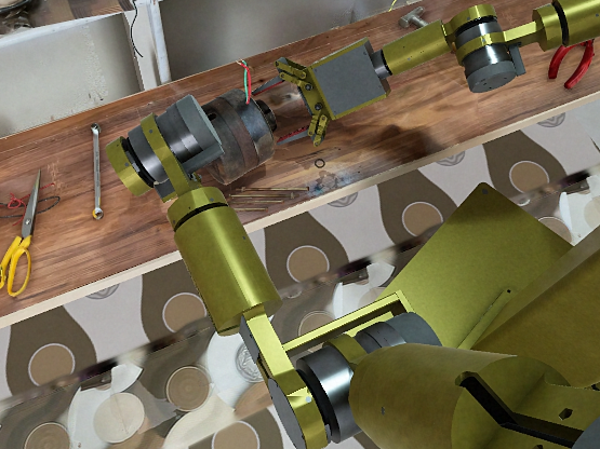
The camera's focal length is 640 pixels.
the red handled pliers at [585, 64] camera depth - 1209 mm
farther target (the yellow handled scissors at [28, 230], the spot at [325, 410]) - the yellow handled scissors at [28, 230]
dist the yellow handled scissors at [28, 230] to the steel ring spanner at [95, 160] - 159 mm
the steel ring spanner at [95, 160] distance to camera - 1052 mm
